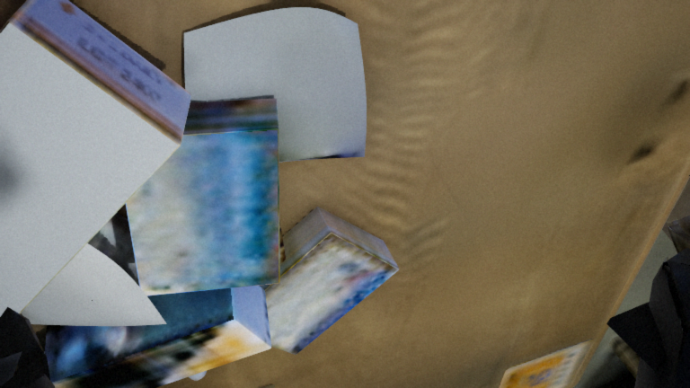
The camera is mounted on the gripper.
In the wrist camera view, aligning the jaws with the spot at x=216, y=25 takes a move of 6 centimeters left and 1 centimeter up.
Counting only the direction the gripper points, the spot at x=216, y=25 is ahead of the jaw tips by 23 centimeters.
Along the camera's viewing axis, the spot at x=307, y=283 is 51 centimeters out.
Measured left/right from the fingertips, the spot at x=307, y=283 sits 2 centimeters left.
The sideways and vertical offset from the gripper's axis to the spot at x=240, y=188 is 5 centimeters left and 7 centimeters down.
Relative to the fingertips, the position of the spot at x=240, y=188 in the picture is higher.
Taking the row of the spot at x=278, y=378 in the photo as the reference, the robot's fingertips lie above it.
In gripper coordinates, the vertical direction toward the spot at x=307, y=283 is down.
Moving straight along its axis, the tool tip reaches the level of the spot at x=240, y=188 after 22 centimeters.
